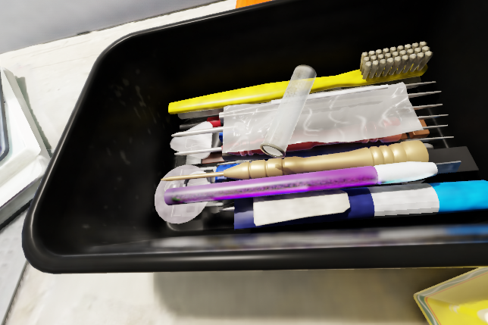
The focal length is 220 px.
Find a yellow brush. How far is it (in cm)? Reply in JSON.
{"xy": [416, 55], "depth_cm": 10.9}
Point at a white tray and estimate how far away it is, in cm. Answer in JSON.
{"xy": [7, 205], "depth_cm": 15.0}
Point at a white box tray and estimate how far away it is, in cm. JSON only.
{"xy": [24, 149], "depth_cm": 15.9}
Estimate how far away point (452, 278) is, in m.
0.094
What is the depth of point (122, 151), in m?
0.117
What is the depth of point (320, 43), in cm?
12.1
